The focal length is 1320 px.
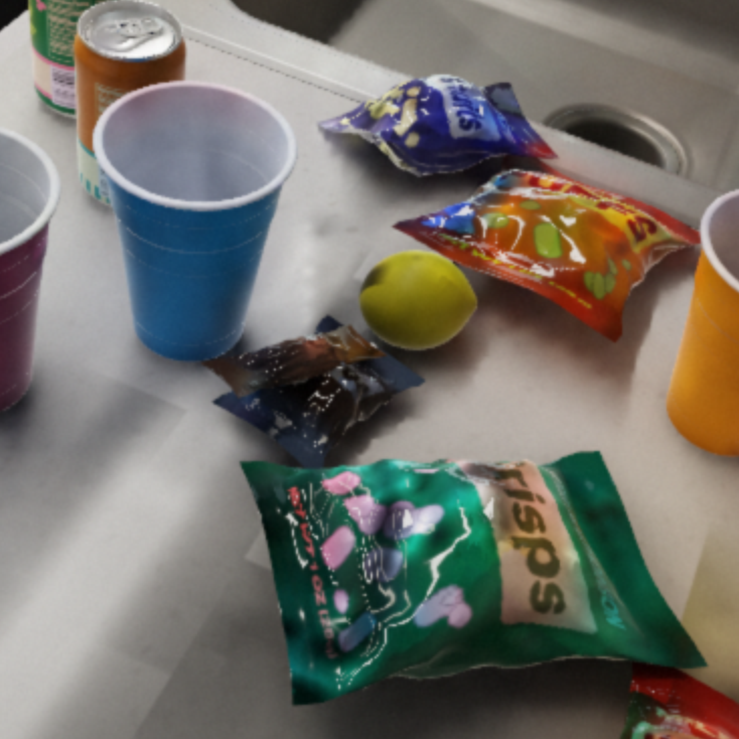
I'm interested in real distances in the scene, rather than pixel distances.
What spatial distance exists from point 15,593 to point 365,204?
1.033ft

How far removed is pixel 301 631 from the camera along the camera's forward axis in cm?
53.2

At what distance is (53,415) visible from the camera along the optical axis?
64.1cm

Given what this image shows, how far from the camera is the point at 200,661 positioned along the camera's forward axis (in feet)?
1.850

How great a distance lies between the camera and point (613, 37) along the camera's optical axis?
3.797 ft

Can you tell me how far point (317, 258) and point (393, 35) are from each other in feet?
1.469

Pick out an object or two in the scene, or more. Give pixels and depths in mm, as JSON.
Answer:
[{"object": "blue cup", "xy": [198, 137], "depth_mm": 652}, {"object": "orange red snack bag", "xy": [530, 220], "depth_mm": 717}, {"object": "green snack bag", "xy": [373, 578], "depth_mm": 545}, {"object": "lemon", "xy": [419, 311], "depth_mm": 664}]

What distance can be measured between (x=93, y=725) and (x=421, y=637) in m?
0.137

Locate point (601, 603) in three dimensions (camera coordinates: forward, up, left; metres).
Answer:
(0.558, -0.099, -0.098)

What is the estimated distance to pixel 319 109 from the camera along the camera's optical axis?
32.70 inches

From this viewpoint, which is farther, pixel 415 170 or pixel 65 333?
pixel 415 170

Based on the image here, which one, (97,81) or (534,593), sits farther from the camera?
(97,81)

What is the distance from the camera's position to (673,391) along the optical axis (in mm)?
677

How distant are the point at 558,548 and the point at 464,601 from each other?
51 mm

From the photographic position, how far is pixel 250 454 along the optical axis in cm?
64.1

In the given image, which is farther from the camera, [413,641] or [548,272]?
[548,272]

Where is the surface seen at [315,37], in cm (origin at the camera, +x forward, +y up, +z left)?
(108.9, 27.6, 4.5)

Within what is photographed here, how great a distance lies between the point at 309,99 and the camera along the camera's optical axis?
2.744 ft
